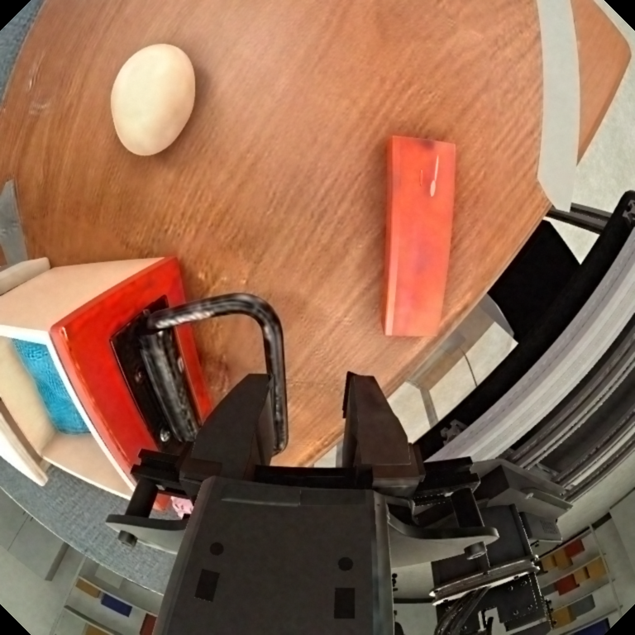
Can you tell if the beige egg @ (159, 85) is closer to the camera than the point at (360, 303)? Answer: Yes
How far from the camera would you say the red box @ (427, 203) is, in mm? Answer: 111 mm
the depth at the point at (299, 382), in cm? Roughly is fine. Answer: 18 cm
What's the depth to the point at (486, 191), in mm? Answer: 118 mm
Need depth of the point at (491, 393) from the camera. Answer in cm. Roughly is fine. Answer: 22 cm
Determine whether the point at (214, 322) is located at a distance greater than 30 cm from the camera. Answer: No
